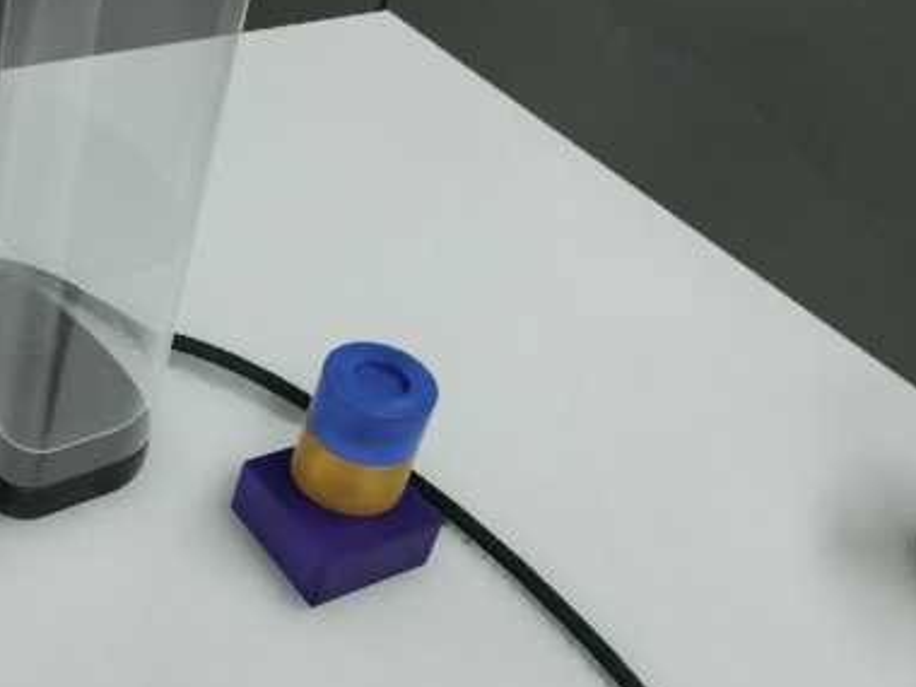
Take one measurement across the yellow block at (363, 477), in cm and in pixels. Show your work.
Real size: about 4.0 cm
Endpoints: (294, 450), (402, 493)
Apparent size = sqrt((402 - 294)^2 + (493 - 450)^2) = 116 px
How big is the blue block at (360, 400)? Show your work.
Real size: about 3.9 cm
Endpoints: (315, 385), (428, 423)
Apparent size = sqrt((428 - 315)^2 + (423 - 385)^2) = 119 px
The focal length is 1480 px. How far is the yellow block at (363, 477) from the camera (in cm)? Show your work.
Distance = focal length * real size / apparent size = 1480 * 4.0 / 116 = 51.0 cm
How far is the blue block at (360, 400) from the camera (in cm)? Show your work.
Distance = focal length * real size / apparent size = 1480 * 3.9 / 119 = 48.5 cm
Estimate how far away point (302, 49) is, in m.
0.828
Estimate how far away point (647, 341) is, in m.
0.693
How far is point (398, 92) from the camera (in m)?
0.820
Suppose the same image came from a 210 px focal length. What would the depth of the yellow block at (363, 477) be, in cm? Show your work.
Distance = focal length * real size / apparent size = 210 * 4.0 / 116 = 7.2 cm
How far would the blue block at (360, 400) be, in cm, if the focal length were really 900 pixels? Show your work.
Distance = focal length * real size / apparent size = 900 * 3.9 / 119 = 29.5 cm
